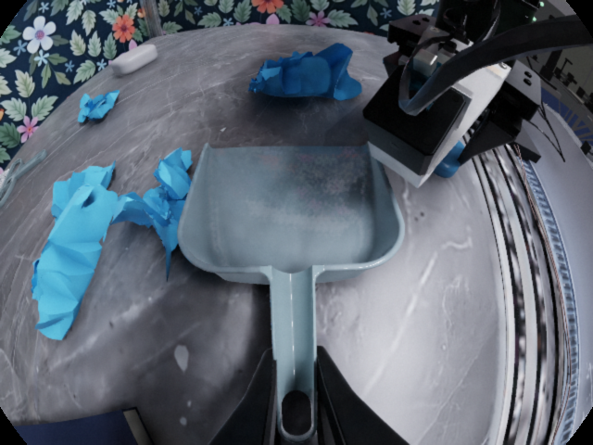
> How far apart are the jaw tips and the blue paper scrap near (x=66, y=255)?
~158 mm.
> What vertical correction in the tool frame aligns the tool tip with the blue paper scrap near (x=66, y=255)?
Up 29 mm.
